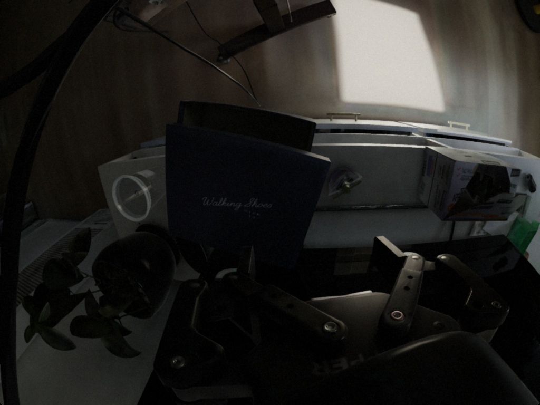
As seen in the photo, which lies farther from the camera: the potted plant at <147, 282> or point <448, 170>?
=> potted plant at <147, 282>
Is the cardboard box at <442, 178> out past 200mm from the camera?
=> Yes.
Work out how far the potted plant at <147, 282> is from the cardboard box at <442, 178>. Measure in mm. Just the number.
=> 724
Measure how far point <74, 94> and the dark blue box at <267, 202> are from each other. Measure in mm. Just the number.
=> 1755
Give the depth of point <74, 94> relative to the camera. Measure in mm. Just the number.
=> 1124
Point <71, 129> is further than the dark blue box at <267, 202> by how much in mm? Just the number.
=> 794
